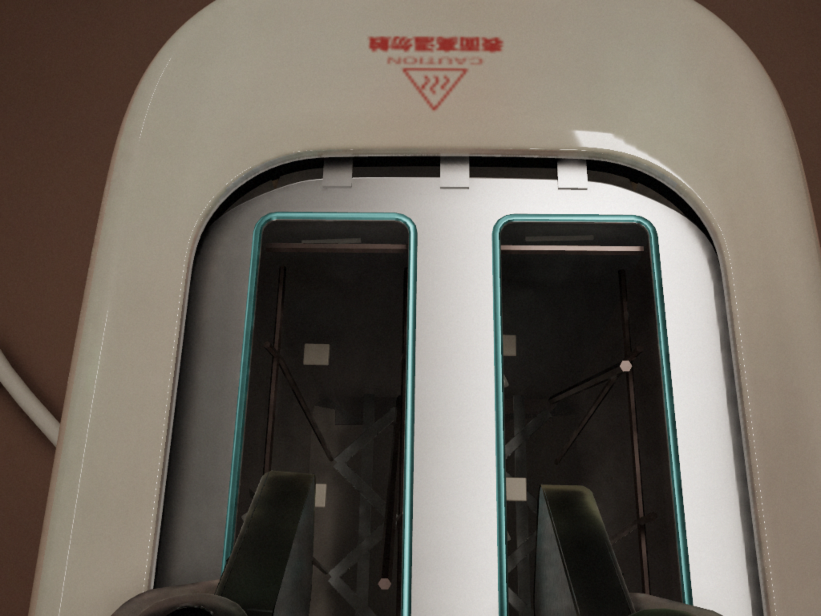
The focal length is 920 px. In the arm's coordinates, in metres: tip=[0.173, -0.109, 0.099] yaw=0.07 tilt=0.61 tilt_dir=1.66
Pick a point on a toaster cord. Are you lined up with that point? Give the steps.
Toaster cord: at (17, 391)
Going straight down, the gripper lands at: (432, 557)
Gap right in the picture ≈ -0.135 m
Gap up in the picture ≈ 0.073 m
Picture right, in the arm's axes = (cos(yaw), sin(yaw)) = (cos(0.07), sin(0.07)) = (0.998, 0.070)
Picture up, in the arm's axes = (-sin(yaw), cos(yaw)) = (-0.070, 0.998)
Move = gap right × picture right + gap up × picture up = -0.135 × (0.998, 0.070) + 0.073 × (-0.070, 0.998) = (-0.140, 0.063) m
New position = tip + move = (0.173, -0.109) + (-0.140, 0.063) = (0.033, -0.046) m
Length of the move = √((-0.140)² + 0.063²) = 0.154 m
Lined up (within 0.02 m)? 0.154 ≥ 0.02, so no
